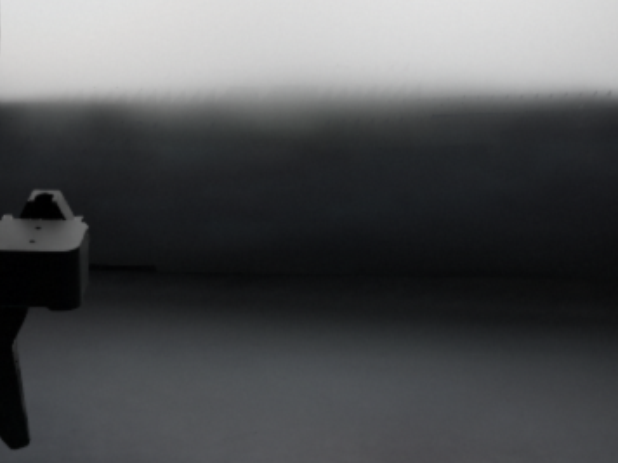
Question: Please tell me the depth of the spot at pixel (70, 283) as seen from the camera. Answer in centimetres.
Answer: approximately 118 centimetres

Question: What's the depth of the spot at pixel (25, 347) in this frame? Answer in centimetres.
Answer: approximately 151 centimetres

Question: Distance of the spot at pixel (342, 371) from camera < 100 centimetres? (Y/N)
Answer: N

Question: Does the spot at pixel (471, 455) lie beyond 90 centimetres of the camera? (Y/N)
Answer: Y

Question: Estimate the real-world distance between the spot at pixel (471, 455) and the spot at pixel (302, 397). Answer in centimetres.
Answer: approximately 12 centimetres

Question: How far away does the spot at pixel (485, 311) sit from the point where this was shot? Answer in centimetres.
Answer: approximately 159 centimetres

